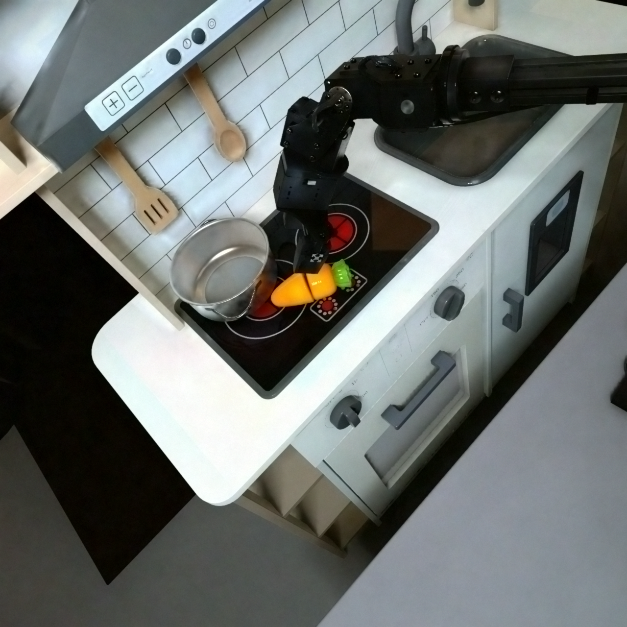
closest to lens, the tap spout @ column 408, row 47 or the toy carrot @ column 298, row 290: the toy carrot
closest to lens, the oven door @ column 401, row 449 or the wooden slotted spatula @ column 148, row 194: the wooden slotted spatula
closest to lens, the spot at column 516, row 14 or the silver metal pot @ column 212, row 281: the silver metal pot @ column 212, row 281
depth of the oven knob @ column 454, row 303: 60.7cm
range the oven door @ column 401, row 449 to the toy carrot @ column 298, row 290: 41.8cm
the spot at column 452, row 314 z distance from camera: 61.2cm
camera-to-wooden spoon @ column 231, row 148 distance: 60.3cm
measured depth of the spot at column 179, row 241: 64.7cm
